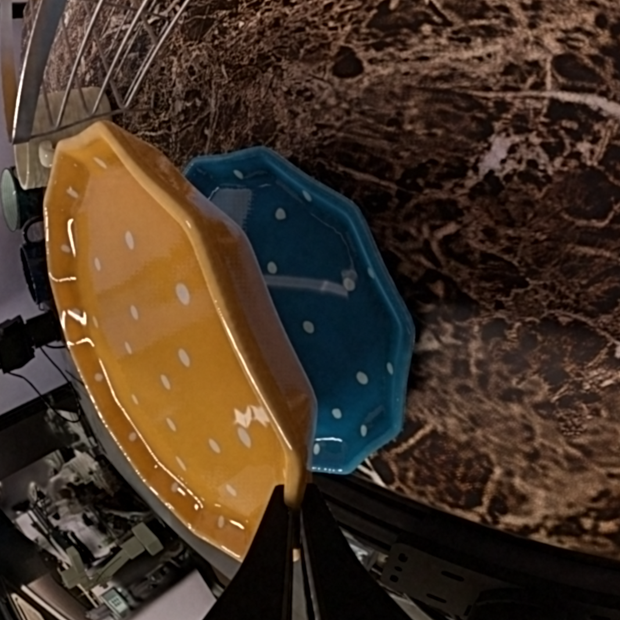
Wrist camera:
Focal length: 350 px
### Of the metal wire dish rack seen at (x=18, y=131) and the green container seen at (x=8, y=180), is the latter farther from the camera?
Yes.

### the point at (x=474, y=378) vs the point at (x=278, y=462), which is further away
The point at (x=474, y=378).

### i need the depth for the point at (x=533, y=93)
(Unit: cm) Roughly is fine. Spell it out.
Ten centimetres.

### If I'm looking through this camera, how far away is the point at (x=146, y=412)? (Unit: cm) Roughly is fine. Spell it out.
Seventeen centimetres.

